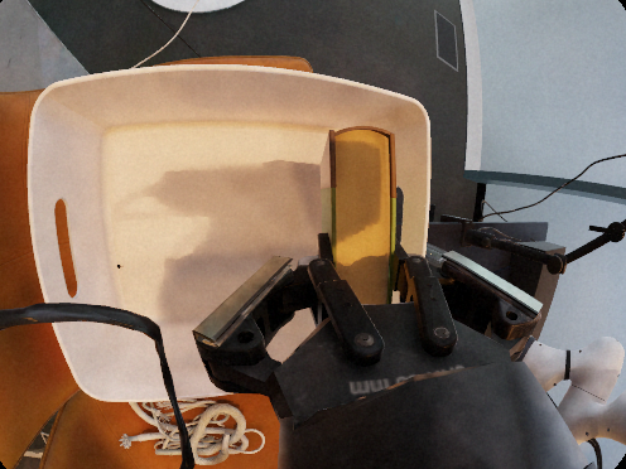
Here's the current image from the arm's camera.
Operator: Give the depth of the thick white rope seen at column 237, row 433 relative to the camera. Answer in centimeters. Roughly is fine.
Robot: 41
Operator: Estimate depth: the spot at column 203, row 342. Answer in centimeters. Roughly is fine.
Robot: 8
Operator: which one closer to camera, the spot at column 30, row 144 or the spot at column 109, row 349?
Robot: spot at column 30, row 144
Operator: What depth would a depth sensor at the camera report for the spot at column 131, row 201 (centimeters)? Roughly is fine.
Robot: 28
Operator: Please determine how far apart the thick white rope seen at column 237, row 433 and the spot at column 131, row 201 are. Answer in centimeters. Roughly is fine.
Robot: 47
